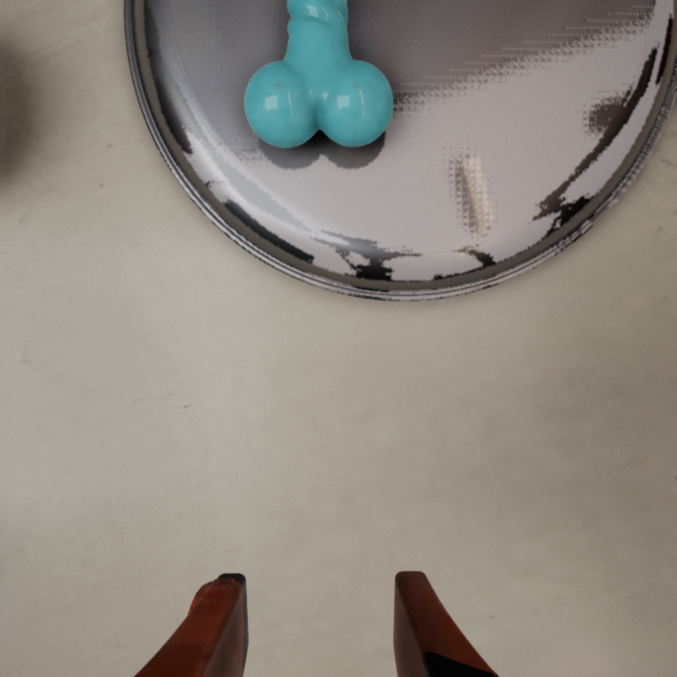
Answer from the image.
Q: Camera distance of the turquoise toy bone at 343,107 in inches? No need to be exact. Tell me briefly.
A: Around 7 inches.
Q: What distance separates point 0,122 from the turquoise toy bone at 343,107 in inches? No need to be exact. Tell me briefly.
A: About 7 inches.
Q: Say the depth of point 198,339. (Unit: inches) No need to be exact. Answer in a sentence.
A: It's 9 inches away.
Q: what is distance of point 282,431 to the camera
(Unit: inches) No need to be exact. Tell me briefly.
A: 9 inches.
